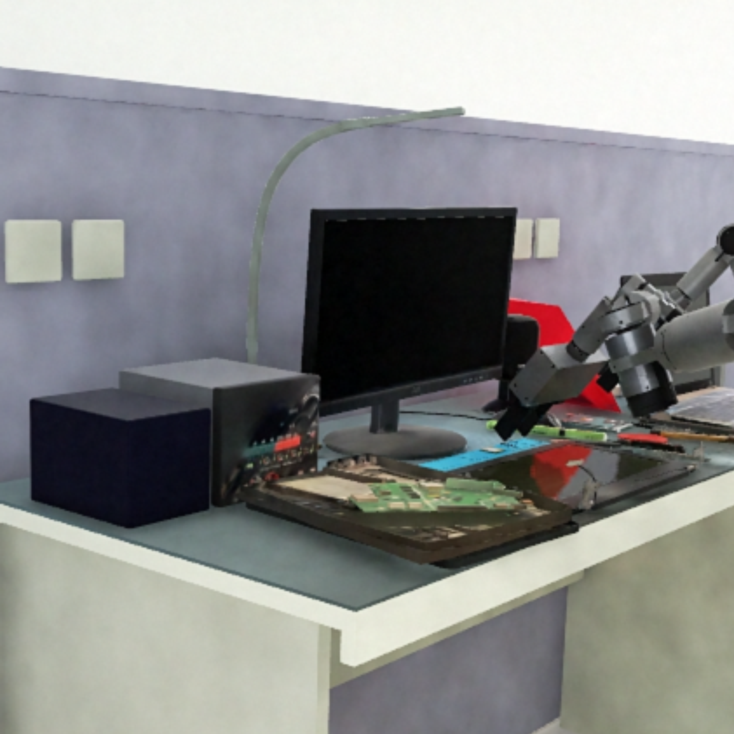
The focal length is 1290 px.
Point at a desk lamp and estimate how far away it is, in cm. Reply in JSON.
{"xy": [365, 122], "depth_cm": 182.0}
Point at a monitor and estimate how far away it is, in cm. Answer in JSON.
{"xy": [398, 281], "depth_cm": 192.5}
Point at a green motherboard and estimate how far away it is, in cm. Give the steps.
Pixel: (389, 501)
Edge pixels: (350, 495), (523, 493)
Size in the image = √((523 - 350)² + (495 - 493)²) = 173 px
True size ≈ 21.4 cm
Distance = focal length × true size / size in the image = 1290 × 21.4 / 173 = 159.6 cm
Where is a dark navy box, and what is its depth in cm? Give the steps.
Pixel: (142, 478)
Edge pixels: (30, 457), (210, 457)
Size in the image = 210 - 30 = 180 px
True size ≈ 22.3 cm
Distance = focal length × true size / size in the image = 1290 × 22.3 / 180 = 159.8 cm
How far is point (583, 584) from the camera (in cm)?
287.2
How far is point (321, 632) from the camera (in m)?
1.342
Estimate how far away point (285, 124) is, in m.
2.024
